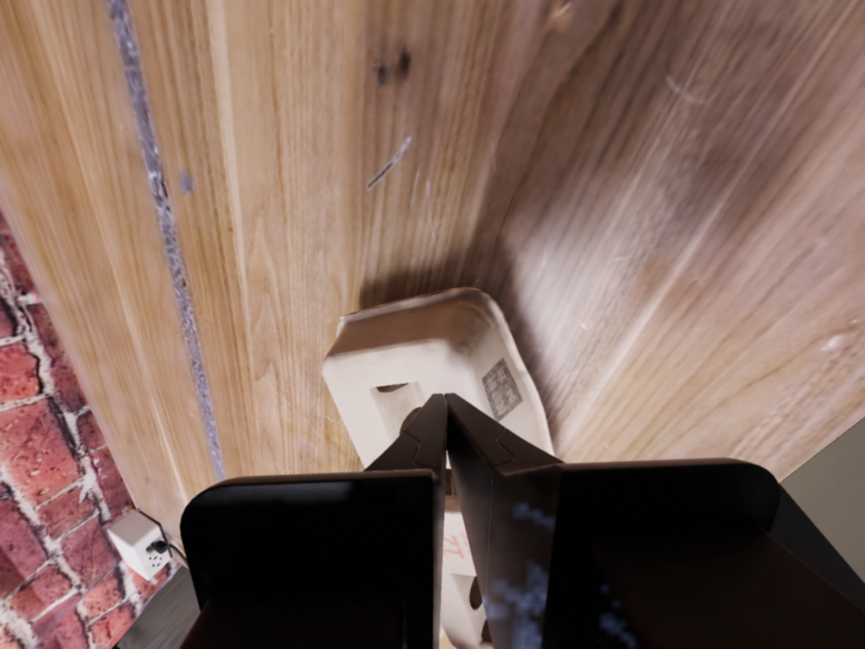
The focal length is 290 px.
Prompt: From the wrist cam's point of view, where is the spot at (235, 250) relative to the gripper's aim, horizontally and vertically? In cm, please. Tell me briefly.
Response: The move is 15.6 centimetres to the left and 5.9 centimetres up.

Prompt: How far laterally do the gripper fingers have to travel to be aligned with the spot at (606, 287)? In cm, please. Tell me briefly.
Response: Best guess: 9.4 centimetres to the right.

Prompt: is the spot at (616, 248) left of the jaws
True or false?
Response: false

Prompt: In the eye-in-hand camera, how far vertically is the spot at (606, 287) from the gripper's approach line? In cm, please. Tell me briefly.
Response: 3.8 centimetres up.

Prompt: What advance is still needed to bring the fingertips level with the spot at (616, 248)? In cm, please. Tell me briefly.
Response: About 5.1 centimetres along the axis.

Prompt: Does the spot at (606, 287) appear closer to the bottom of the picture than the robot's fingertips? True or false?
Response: False.

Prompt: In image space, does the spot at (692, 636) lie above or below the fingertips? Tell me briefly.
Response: In the image, the spot at (692, 636) is below the fingertips.

